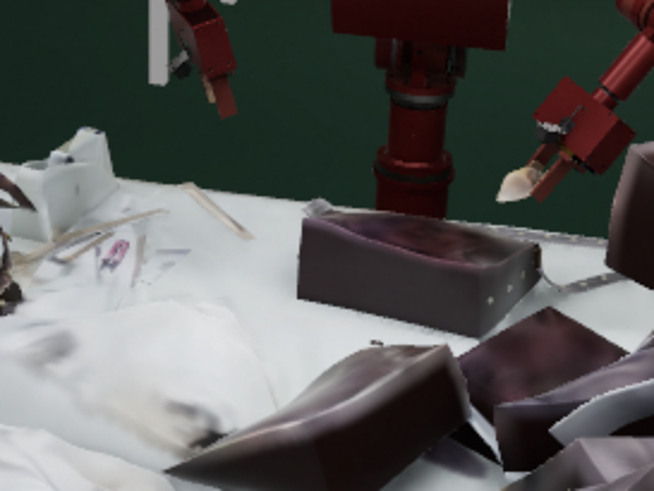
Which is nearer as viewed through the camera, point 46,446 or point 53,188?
point 46,446

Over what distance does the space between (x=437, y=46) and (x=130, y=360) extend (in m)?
1.048

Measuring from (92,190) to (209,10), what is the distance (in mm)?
451

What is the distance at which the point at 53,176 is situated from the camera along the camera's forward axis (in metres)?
2.516

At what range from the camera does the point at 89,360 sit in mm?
2010

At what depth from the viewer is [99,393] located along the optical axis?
1.970m

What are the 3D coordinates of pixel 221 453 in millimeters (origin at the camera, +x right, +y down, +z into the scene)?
(-114, 227, 1878)

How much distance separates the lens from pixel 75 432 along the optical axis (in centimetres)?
195.6

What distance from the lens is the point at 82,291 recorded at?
2385 mm

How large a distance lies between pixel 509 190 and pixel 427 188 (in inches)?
27.64

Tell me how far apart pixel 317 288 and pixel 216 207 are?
1.115 feet

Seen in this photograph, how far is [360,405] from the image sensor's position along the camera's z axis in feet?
6.142

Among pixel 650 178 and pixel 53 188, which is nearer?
pixel 650 178

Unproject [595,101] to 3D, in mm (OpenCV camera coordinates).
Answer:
(355, -191, 2247)

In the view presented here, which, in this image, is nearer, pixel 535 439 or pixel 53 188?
pixel 535 439

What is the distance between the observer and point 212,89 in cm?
239.9

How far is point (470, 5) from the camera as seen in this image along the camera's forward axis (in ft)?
8.936
